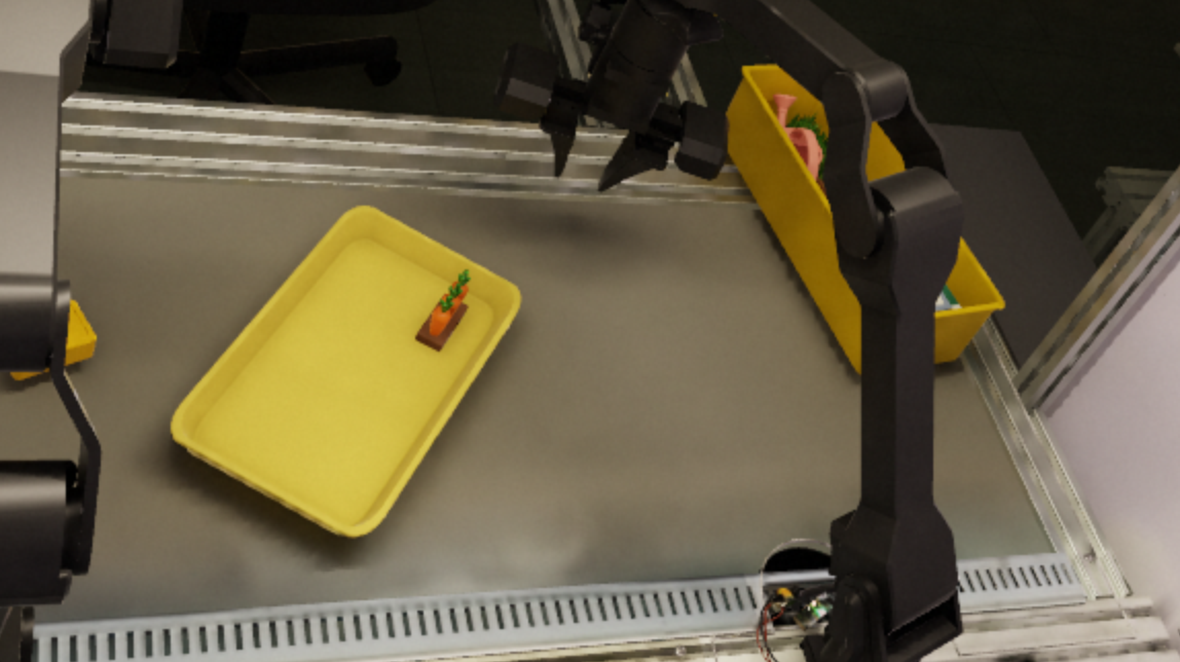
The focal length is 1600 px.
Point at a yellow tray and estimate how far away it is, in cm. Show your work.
Location: (344, 436)
Edges: (261, 309), (442, 427)
Size in the image = sqrt((442 - 261)^2 + (427 - 309)^2) = 216 px
Physical size: about 16.0 cm
Depth = focal length * physical size / size in the image = 1600 * 16.0 / 216 = 118.5 cm
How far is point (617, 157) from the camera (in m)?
1.292
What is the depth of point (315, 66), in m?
2.417
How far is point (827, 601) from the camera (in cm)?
120.3
